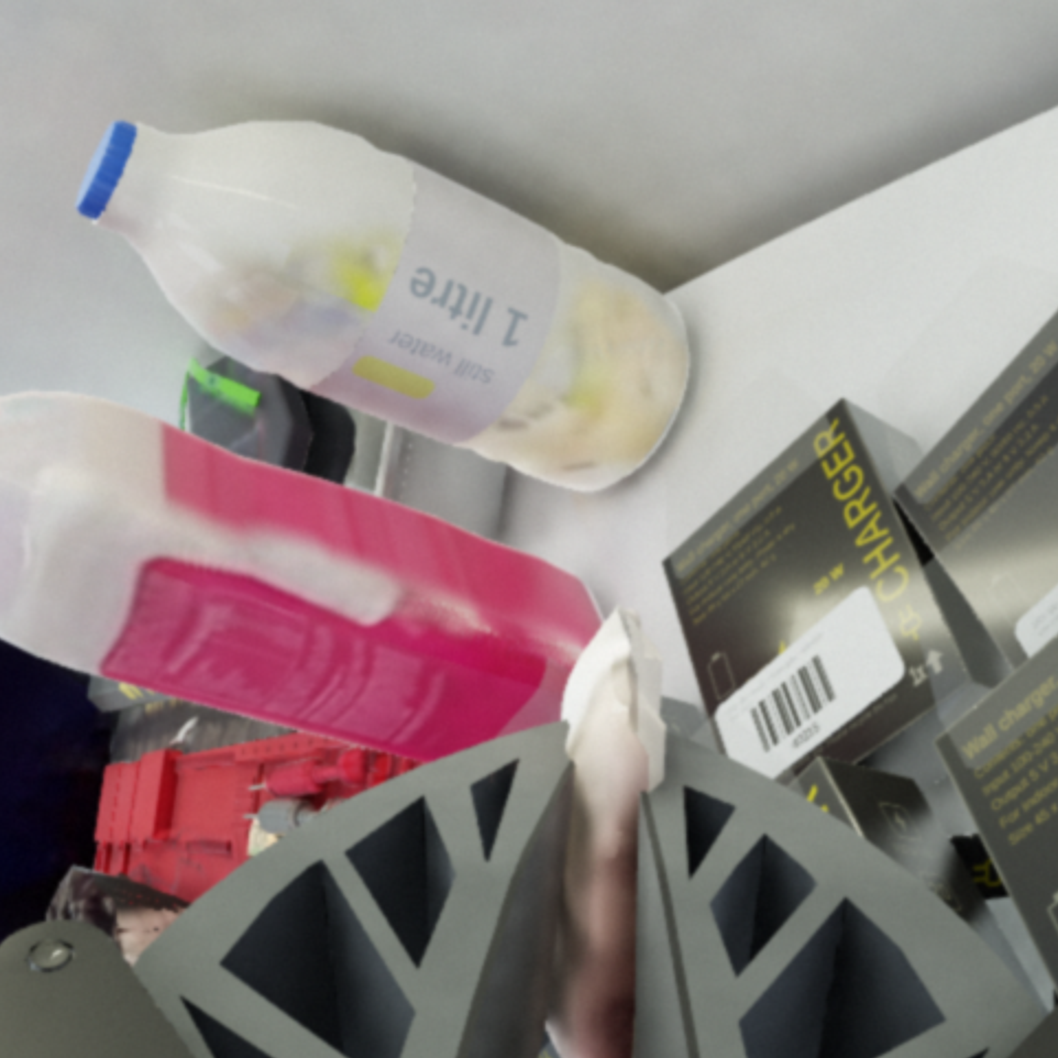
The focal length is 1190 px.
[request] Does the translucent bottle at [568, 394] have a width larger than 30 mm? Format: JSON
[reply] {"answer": true}
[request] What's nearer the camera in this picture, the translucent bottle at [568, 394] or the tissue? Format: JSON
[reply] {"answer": "tissue"}
